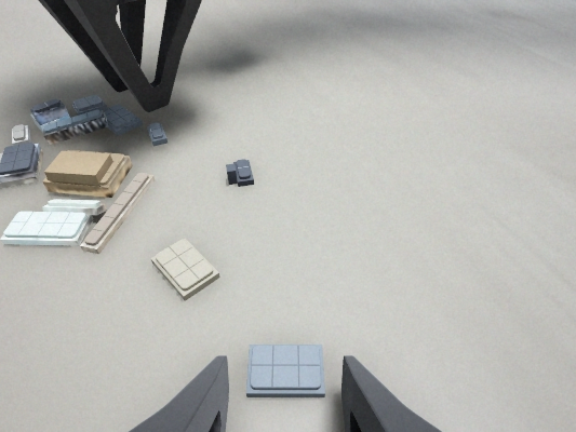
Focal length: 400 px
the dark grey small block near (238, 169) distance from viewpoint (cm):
19.3
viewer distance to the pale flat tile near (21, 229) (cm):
16.4
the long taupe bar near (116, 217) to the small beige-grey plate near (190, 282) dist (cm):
5.1
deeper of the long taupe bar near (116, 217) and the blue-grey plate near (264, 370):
long taupe bar
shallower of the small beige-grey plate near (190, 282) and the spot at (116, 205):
small beige-grey plate near (190, 282)
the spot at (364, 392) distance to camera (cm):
8.7
